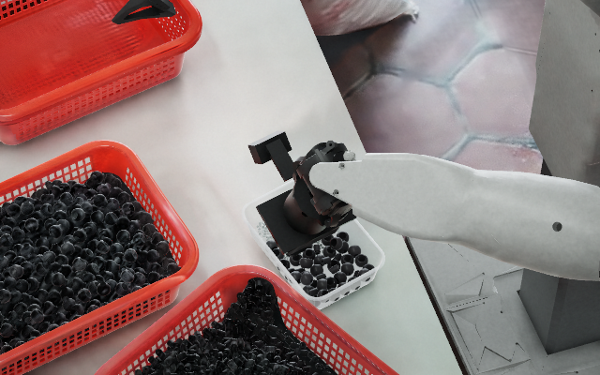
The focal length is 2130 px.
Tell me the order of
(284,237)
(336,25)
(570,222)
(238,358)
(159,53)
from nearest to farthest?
1. (570,222)
2. (284,237)
3. (238,358)
4. (159,53)
5. (336,25)

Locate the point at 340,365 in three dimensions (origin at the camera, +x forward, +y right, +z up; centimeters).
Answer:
(263.8, 5.1, -22.1)

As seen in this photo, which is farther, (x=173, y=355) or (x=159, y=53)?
(x=159, y=53)

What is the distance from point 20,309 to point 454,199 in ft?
2.157

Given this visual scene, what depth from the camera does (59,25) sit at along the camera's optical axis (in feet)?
9.944

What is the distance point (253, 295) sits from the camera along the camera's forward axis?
266.9 cm

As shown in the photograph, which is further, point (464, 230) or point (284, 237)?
point (284, 237)

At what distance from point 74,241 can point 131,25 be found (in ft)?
1.402

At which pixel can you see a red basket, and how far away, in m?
(109, 157), 2.815 m

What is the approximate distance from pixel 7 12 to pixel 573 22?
2.757 feet

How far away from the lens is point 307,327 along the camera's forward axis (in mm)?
2653

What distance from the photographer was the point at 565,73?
2739 millimetres

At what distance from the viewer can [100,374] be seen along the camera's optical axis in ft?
8.461

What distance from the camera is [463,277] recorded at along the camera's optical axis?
325.3 centimetres

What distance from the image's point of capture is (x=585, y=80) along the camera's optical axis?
2676mm

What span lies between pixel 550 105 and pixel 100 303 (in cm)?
65.3

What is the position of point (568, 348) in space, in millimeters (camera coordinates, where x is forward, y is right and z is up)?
(3178, 402, -240)

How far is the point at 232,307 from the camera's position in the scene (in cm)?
269.0
